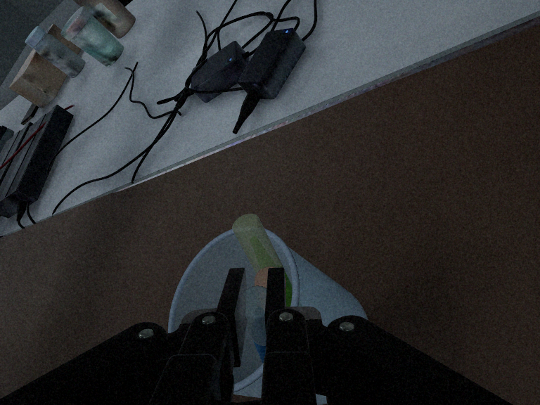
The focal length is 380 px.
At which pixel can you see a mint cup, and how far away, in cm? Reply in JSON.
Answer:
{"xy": [97, 41], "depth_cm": 86.1}

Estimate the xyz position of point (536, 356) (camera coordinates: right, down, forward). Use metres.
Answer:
(0.137, 0.079, 0.196)

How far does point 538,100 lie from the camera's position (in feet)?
0.843

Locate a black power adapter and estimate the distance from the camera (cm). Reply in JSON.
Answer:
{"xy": [285, 50], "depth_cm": 43.3}

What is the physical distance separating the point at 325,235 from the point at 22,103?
145.0 centimetres

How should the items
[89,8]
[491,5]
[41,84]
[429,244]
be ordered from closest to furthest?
[429,244], [491,5], [89,8], [41,84]

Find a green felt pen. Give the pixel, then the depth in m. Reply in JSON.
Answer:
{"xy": [253, 230], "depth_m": 0.187}

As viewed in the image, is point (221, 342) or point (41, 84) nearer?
point (221, 342)

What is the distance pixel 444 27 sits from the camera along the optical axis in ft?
1.119

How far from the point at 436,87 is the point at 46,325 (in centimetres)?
54.2

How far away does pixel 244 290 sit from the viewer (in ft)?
0.510

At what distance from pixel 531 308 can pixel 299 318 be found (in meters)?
0.163

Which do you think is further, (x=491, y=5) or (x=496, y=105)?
(x=491, y=5)

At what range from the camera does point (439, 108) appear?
30.1 cm

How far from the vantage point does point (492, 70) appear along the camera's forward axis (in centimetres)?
28.9

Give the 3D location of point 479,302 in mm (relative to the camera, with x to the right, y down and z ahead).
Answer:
(122, 59, 222)

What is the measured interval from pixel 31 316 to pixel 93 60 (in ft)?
2.485

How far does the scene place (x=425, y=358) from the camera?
9.6cm

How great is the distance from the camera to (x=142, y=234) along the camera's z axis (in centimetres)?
47.3

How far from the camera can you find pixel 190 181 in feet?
1.526
